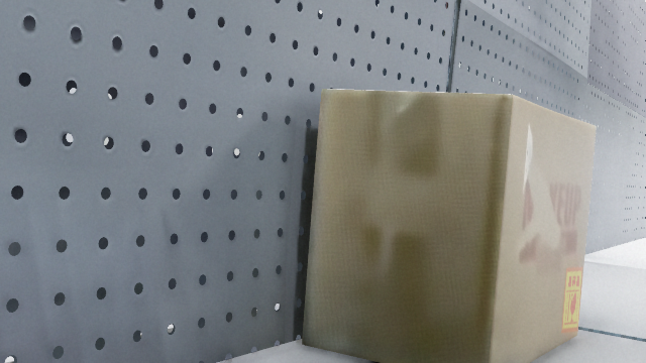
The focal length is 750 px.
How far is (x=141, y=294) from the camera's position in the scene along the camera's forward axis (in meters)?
0.396

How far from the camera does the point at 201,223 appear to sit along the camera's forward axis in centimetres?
43.4

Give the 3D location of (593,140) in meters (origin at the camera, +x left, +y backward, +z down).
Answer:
(-0.213, -0.589, -0.032)

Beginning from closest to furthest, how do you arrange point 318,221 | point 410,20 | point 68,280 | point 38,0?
1. point 38,0
2. point 68,280
3. point 318,221
4. point 410,20

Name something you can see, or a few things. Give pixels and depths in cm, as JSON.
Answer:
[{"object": "brown cardboard box", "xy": [505, 195], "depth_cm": 42.7}]

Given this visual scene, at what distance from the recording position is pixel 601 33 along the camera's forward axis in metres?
1.274

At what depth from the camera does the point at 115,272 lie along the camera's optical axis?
381mm

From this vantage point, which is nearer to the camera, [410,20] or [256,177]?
[256,177]

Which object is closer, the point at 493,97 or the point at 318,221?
the point at 493,97

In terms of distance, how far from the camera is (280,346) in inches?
19.29

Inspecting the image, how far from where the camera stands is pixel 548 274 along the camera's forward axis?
51.5 cm

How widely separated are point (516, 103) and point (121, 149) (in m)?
0.221

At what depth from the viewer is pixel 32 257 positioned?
1.112 ft

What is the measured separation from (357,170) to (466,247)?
85mm

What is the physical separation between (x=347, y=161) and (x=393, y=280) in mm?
81

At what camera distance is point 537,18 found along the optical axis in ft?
3.021

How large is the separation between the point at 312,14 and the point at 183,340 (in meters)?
0.232

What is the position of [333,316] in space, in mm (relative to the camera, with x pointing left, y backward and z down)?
(-7, -481, 87)
